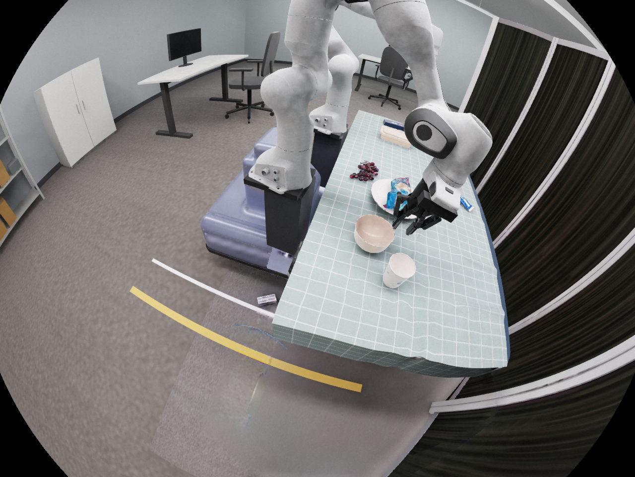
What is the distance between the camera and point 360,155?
39.17 inches

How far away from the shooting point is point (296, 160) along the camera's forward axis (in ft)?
2.268

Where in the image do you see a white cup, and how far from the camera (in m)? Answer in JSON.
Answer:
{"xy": [404, 266], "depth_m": 0.595}

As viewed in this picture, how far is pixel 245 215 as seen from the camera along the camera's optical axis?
1.162 meters

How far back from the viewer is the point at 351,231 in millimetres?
708

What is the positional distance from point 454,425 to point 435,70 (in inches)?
49.10

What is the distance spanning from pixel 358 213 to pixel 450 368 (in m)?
0.546

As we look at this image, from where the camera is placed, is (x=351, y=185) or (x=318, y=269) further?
(x=351, y=185)

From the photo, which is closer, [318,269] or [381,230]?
[318,269]

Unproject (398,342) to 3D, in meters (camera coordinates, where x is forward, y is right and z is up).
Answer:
(0.508, 0.192, -0.248)

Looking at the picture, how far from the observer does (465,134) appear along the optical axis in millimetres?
353

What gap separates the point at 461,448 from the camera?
50.9 cm

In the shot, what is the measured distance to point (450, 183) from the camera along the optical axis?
0.425 m

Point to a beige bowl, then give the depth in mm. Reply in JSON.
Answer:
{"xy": [377, 230], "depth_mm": 698}

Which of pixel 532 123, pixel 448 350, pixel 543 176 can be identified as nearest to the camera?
pixel 448 350

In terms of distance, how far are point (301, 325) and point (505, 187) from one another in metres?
1.552

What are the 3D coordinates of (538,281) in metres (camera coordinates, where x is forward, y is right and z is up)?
(0.848, 1.154, -0.225)

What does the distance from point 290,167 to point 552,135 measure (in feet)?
4.624

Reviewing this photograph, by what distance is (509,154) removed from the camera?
117.8 cm
